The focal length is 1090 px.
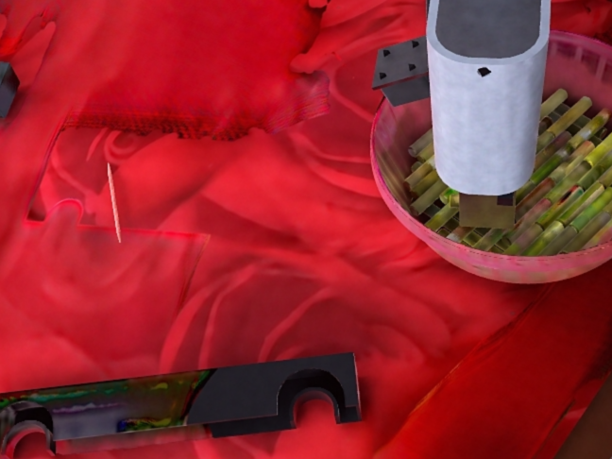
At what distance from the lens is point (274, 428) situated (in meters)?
0.566

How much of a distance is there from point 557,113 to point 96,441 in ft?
1.099

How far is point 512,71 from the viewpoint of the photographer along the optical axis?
0.416 metres

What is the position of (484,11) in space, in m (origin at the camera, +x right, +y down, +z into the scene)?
(0.071, -0.087, 0.433)

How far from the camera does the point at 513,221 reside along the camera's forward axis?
0.589 meters

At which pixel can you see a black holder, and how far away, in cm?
(280, 389), 57.7 cm

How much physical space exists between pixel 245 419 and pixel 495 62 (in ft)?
0.817

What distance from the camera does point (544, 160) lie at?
0.633m

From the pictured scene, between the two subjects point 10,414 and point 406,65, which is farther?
point 10,414

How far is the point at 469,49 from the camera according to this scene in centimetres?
42.0

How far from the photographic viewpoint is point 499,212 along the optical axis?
0.584 m

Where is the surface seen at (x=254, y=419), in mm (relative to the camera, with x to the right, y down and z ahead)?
(-27, 99, 570)

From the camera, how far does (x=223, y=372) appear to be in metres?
0.564

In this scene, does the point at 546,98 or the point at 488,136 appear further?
the point at 546,98

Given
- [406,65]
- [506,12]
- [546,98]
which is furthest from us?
[546,98]

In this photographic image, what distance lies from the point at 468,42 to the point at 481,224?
190 millimetres

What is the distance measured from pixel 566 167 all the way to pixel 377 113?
0.114m

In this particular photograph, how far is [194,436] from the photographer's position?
56.9 cm
